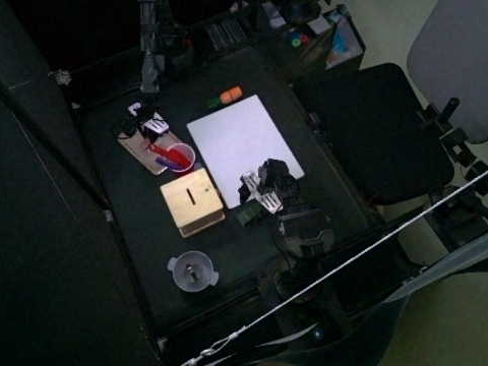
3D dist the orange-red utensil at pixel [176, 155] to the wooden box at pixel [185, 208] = 0.2 m.
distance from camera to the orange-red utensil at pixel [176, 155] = 1.4 m.
